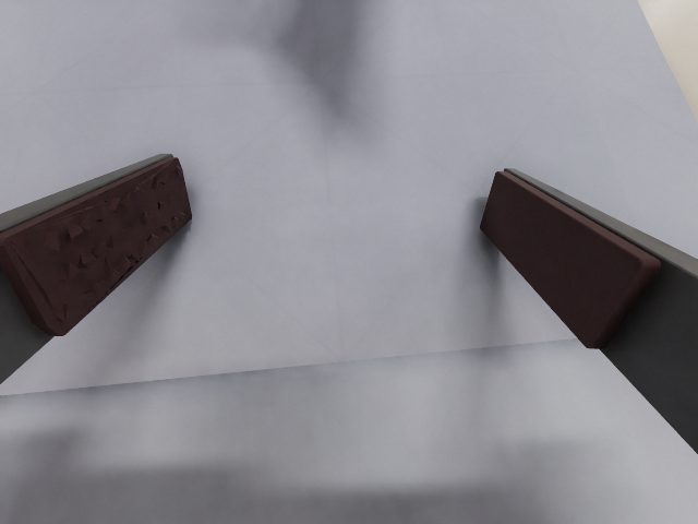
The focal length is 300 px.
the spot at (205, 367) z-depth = 8.5cm
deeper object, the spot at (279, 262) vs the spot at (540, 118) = the spot at (540, 118)
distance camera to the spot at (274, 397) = 8.6cm
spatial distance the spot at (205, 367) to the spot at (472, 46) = 15.4cm
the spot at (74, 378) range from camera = 8.3cm
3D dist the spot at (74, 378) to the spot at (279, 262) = 6.3cm
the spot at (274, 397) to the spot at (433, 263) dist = 6.3cm
